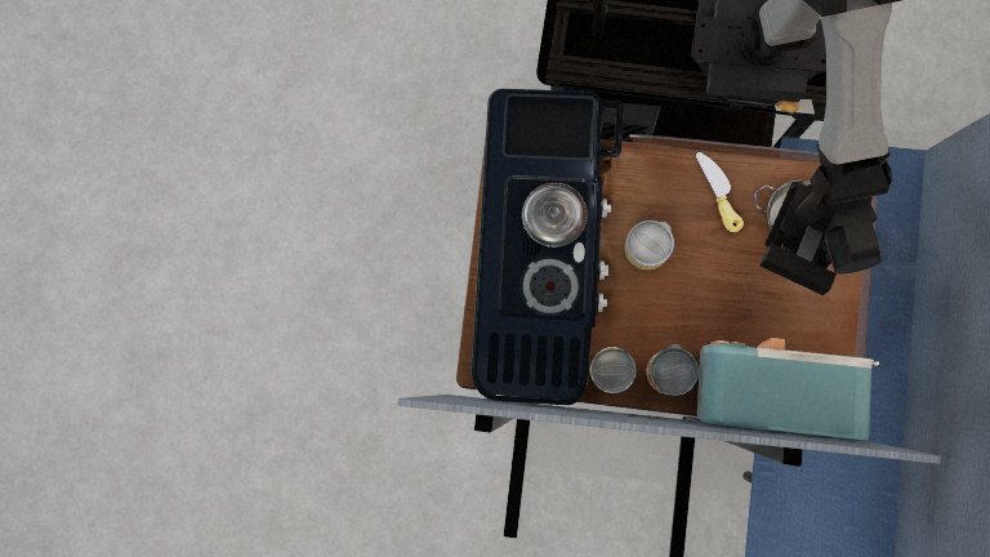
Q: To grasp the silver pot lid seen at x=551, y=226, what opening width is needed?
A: About 0.3 feet across.
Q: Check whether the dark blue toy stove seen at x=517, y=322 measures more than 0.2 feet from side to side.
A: Yes.
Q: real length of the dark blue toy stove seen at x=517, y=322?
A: 1.5 feet, roughly.
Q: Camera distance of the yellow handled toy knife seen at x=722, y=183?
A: Its depth is about 4.7 feet.
